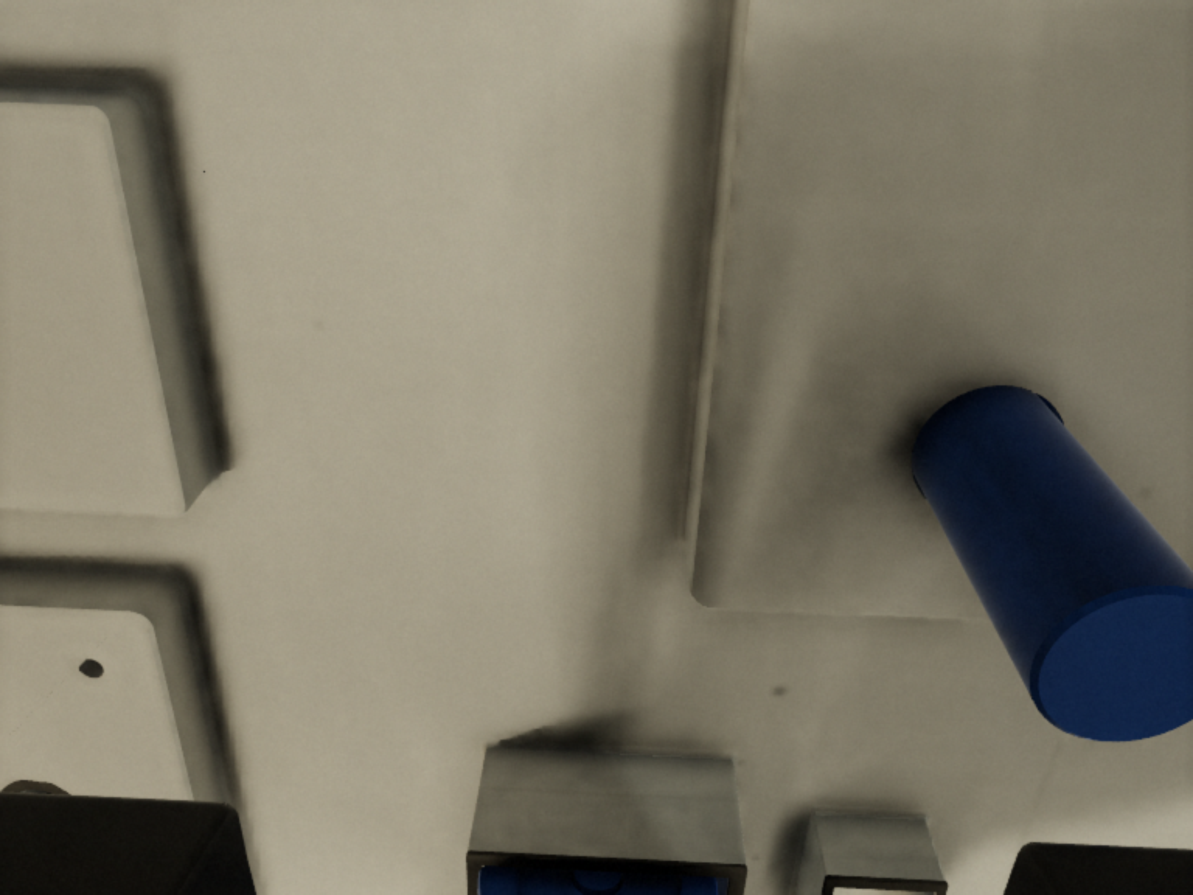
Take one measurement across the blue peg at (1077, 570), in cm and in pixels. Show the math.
Physical size ≈ 3.9 cm
Edges: (981, 387), (1163, 733)
Apparent size = √((1163 − 981)² + (733 − 387)²) = 391 px
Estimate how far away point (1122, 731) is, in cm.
7.9
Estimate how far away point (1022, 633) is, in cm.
7.8
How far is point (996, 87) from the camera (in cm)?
9.0
